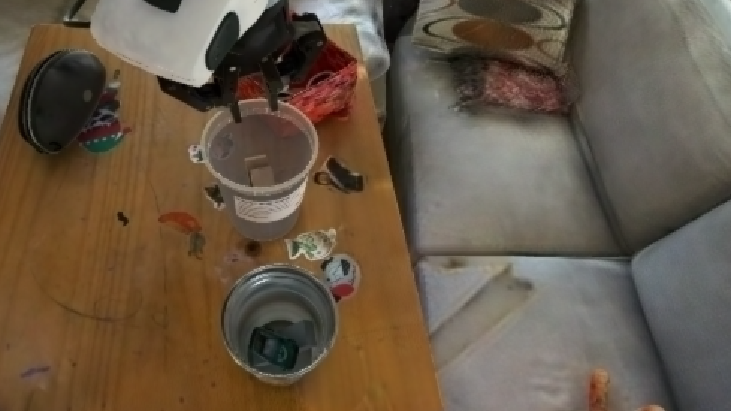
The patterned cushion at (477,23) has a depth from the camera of 1.4 meters.
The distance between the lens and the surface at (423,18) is 1.5 meters.
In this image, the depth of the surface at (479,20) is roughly 1.4 meters.
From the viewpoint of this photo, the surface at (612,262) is 1.3 meters away.
